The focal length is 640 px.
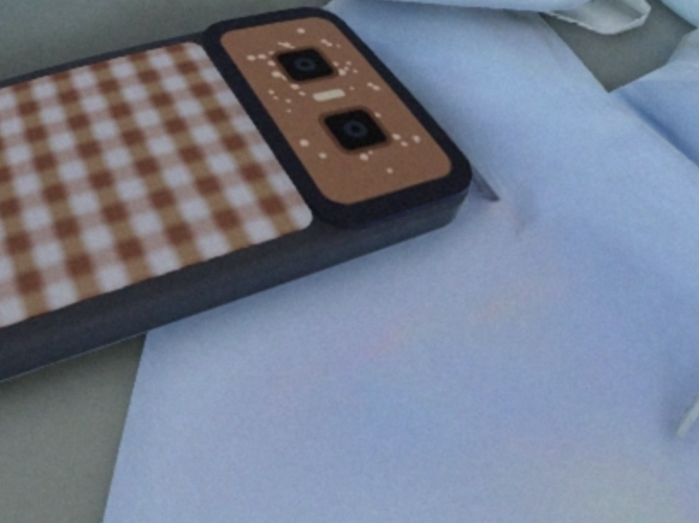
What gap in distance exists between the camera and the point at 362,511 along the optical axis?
119mm

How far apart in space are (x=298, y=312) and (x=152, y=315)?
1.32 inches

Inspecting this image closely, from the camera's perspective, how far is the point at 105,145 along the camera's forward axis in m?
0.143

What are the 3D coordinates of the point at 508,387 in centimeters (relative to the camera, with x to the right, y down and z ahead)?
(3.7, 2.9, 14.2)

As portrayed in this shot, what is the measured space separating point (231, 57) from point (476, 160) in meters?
0.076

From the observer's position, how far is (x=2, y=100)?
146 millimetres

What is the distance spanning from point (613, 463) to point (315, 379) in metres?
0.073

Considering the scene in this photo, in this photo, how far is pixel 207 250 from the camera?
5.17 inches

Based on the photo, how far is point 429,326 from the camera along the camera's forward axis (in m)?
0.148

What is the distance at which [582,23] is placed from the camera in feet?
0.841

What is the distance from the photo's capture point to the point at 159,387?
125 mm

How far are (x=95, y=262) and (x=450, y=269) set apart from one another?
84mm

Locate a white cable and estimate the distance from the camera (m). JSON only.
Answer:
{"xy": [680, 427], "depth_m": 0.142}

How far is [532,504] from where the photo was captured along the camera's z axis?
127 millimetres

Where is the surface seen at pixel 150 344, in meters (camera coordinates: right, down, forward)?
(-0.042, 0.018, 0.130)
